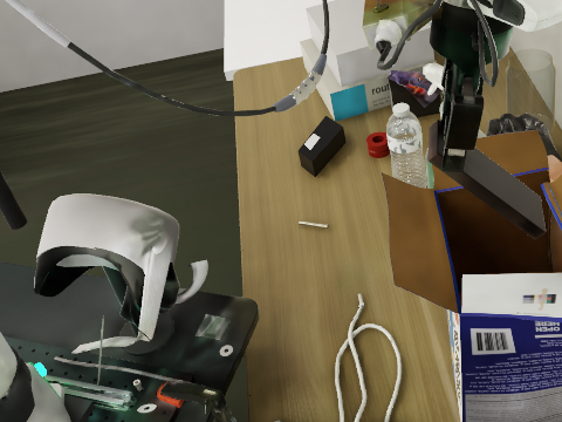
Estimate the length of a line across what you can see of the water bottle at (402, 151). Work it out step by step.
Physical size ~ 5.8 cm
Edges: (390, 153), (422, 149)
Size in the image = sqrt((422 - 390)**2 + (153 - 149)**2) = 32 px
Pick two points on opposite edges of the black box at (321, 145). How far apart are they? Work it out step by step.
Physical size ~ 6.4 cm
Edges: (309, 136), (333, 155)
Size in the image = sqrt((333 - 309)**2 + (155 - 136)**2) = 31 px
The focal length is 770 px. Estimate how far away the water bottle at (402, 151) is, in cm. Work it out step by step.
Depth = focal length * physical size / size in the image = 770 * 5.8 / 32 = 139.6 cm
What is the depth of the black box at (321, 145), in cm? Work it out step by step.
Depth = focal length * physical size / size in the image = 770 * 6.4 / 31 = 159.0 cm
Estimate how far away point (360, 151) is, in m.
1.57
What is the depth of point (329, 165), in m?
1.55
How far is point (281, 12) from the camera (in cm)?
212.5
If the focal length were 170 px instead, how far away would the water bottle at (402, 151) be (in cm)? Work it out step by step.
Depth = focal length * physical size / size in the image = 170 * 5.8 / 32 = 30.8 cm
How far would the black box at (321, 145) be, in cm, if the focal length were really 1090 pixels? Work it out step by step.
Depth = focal length * physical size / size in the image = 1090 * 6.4 / 31 = 225.0 cm
